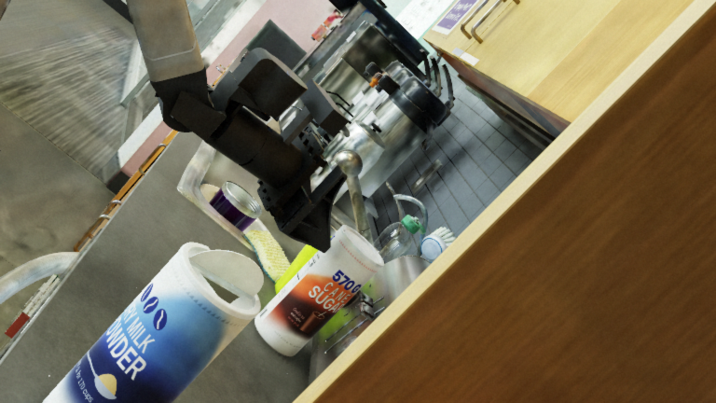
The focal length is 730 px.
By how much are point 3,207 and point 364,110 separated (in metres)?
1.283

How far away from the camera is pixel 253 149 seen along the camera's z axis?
0.816 m

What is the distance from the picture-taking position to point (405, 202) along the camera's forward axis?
2.060 metres

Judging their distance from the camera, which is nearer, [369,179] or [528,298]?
[528,298]

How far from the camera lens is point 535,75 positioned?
1.009m

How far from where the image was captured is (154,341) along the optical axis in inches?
20.86

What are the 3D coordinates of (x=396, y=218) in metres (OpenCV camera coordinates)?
(0.107, 0.048, 2.024)

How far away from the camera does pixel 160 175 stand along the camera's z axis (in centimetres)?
116.4

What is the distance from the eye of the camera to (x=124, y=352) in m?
0.536

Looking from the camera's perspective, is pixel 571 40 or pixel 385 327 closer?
pixel 385 327

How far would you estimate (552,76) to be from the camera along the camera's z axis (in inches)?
37.31

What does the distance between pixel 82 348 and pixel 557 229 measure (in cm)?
49.2

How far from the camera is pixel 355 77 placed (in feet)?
7.872

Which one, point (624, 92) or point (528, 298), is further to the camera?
point (528, 298)

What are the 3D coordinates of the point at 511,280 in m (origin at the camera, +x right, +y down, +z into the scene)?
(0.075, 0.039, 0.358)

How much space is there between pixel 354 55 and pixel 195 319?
1939 mm

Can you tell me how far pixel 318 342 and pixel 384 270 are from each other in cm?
14.3

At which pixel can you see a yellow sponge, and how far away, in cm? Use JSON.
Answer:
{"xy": [266, 252], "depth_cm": 118.9}
